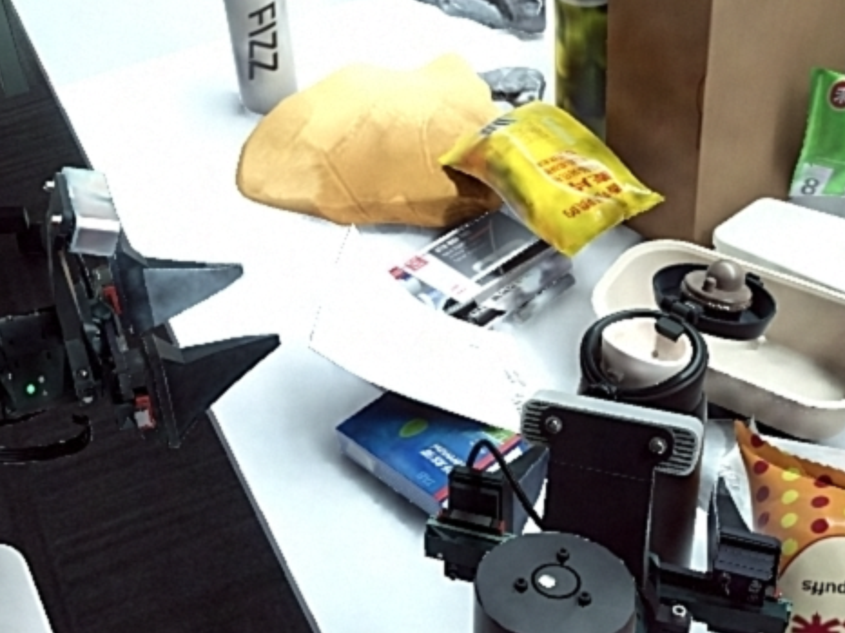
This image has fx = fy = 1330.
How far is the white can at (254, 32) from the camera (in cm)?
122.1
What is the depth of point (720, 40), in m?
0.894
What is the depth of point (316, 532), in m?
0.855
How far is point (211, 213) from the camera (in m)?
1.142
